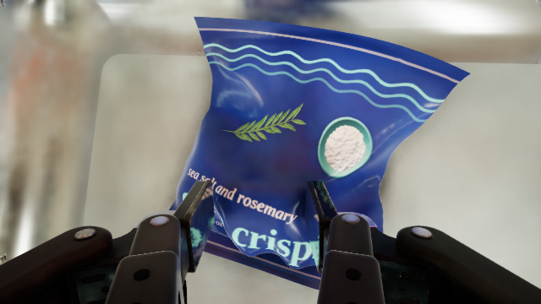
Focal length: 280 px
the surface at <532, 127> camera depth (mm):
163
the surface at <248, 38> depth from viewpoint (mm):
148
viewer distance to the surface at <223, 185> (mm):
138
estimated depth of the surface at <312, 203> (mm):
108
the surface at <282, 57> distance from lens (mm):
149
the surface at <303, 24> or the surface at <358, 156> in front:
surface at <358, 156>
